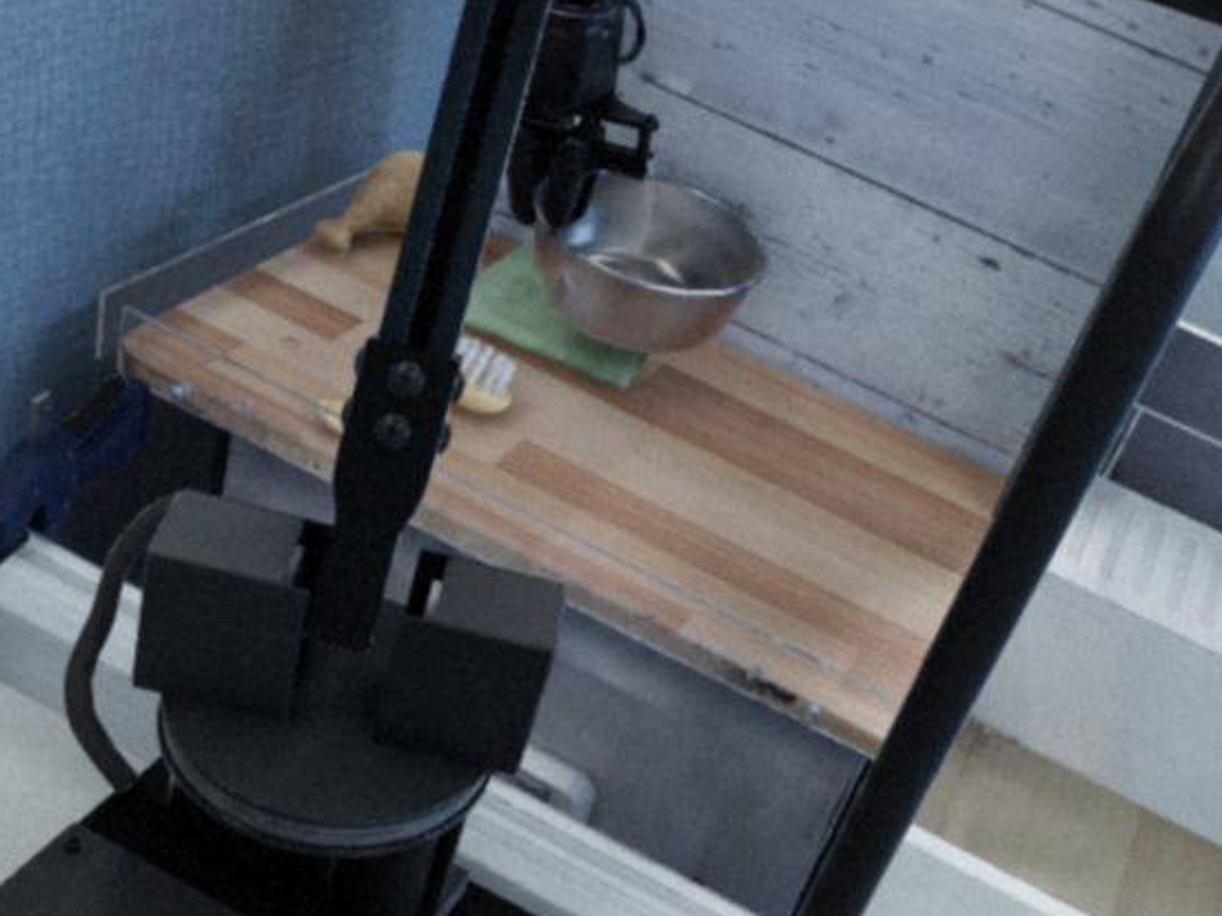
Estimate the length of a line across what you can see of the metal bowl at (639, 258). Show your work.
Actual size ≈ 11.4 cm
Opposite edges: (535, 260), (769, 260)
Apparent size = 769 − 535 = 234 px
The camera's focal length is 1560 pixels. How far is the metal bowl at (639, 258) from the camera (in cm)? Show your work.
Distance from the camera = focal length × actual size ÷ apparent size = 1560 × 11.4 ÷ 234 = 76.0 cm
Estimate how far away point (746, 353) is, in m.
0.85
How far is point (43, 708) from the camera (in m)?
0.58
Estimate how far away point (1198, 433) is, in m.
0.79
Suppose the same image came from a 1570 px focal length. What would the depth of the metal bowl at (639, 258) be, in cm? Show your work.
Distance from the camera = focal length × actual size ÷ apparent size = 1570 × 11.4 ÷ 234 = 76.5 cm
